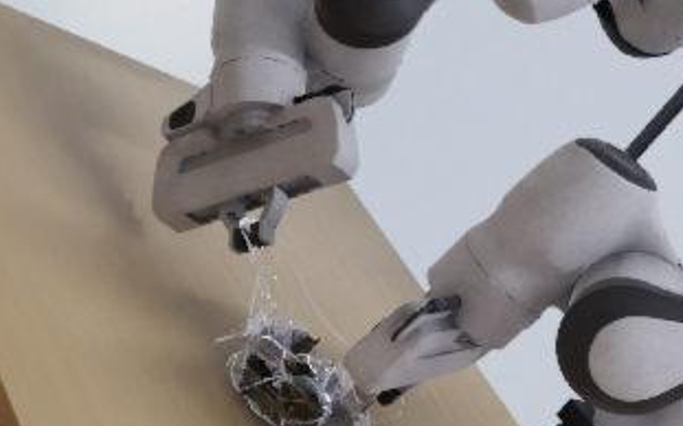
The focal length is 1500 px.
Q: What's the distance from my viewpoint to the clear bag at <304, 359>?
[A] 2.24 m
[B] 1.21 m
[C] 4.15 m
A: [B]
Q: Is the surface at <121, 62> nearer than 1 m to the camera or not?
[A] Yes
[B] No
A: [B]
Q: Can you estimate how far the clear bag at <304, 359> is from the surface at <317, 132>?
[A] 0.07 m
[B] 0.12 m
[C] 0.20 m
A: [C]
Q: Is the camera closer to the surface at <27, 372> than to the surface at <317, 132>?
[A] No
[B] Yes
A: [B]
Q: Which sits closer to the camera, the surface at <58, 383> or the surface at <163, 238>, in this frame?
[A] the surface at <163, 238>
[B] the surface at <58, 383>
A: [B]
